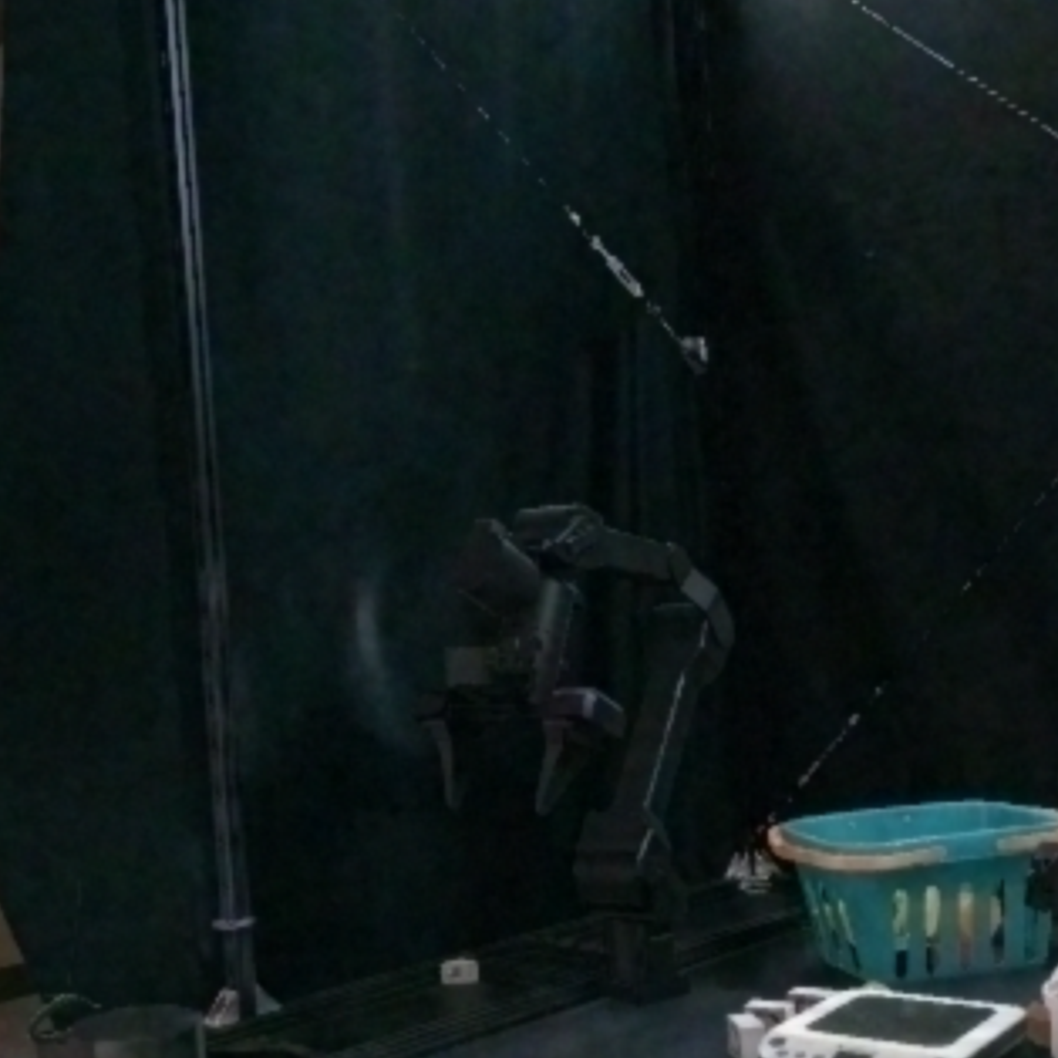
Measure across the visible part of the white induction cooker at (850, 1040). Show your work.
Real size: about 16.4 cm
Endpoints: (768, 1031), (997, 1057)
Apparent size = sqrt((997 - 768)^2 + (1057 - 1031)^2) = 230 px
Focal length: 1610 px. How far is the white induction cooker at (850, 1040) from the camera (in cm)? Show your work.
Depth = focal length * real size / apparent size = 1610 * 16.4 / 230 = 114.8 cm
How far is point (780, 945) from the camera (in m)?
1.638
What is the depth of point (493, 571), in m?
1.322
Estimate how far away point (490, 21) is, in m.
1.782
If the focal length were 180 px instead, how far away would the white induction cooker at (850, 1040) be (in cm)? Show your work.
Depth = focal length * real size / apparent size = 180 * 16.4 / 230 = 12.8 cm
